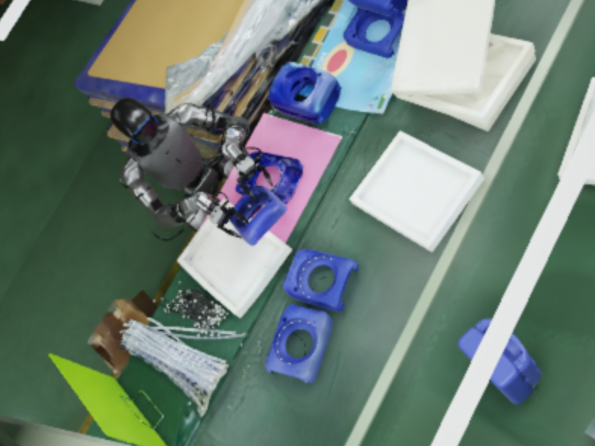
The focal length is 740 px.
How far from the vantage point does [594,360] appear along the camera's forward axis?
1.958 metres

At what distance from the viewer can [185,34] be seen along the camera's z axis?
293.8cm

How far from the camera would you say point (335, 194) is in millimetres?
2539

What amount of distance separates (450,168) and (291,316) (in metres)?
0.687

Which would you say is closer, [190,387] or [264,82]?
[190,387]

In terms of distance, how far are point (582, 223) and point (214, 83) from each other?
4.378 feet

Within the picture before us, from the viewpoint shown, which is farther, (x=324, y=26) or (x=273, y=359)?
(x=324, y=26)

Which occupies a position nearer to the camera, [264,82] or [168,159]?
[168,159]

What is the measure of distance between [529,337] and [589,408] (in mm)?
245

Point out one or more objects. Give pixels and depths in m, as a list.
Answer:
- foam tray (395,191): 2.401 m
- lime green panel (124,418): 2.355 m
- stacked white tray (433,55): 2.344 m
- loose stretch film (276,14): 2.771 m

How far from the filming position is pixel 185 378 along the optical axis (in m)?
2.456

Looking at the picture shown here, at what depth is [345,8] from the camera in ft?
9.303

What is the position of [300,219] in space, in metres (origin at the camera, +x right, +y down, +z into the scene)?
(0.010, -0.010, 2.543)

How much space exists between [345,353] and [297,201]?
0.578 m

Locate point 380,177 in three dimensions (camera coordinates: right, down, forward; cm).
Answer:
(27.4, -14.9, 245.1)

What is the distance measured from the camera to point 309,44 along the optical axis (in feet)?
9.355

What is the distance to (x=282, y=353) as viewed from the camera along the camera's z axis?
7.721 feet

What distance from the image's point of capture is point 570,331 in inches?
79.35
